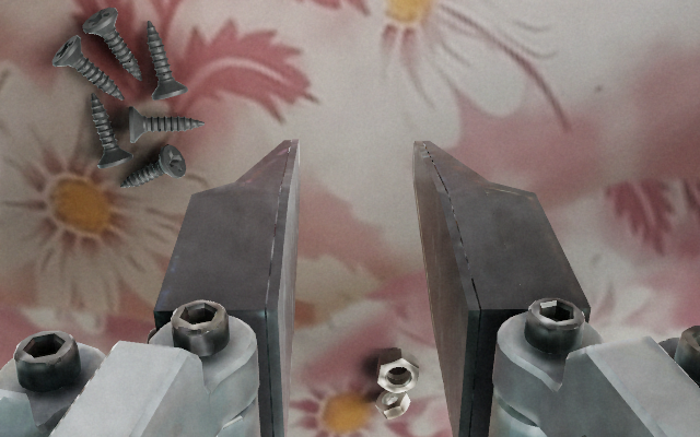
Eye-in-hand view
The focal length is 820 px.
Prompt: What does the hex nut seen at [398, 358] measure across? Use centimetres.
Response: 1.1

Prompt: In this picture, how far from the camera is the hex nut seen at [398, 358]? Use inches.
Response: 8.3

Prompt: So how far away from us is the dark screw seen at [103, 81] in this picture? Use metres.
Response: 0.175

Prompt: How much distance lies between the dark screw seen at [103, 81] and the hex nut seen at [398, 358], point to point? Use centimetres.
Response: 9.9

